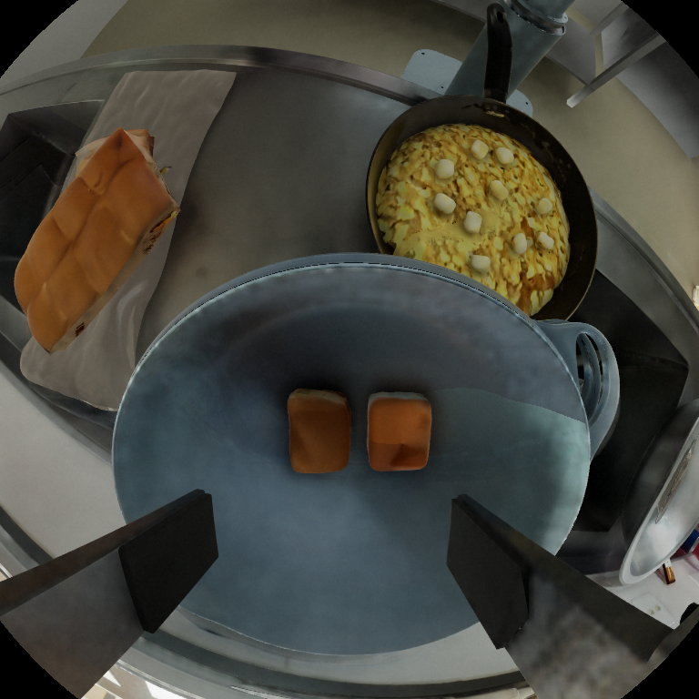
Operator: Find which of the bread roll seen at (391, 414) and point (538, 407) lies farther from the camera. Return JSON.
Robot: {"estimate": "bread roll seen at (391, 414)"}
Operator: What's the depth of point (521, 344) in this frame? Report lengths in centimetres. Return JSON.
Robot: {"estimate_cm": 15.2}
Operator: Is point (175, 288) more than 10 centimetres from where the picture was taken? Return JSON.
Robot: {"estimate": true}
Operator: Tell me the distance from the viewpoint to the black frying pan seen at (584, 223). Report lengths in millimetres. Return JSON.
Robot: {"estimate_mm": 264}
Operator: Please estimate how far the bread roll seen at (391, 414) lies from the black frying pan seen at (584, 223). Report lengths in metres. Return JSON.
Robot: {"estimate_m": 0.319}
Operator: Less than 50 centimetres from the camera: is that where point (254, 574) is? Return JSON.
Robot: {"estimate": true}
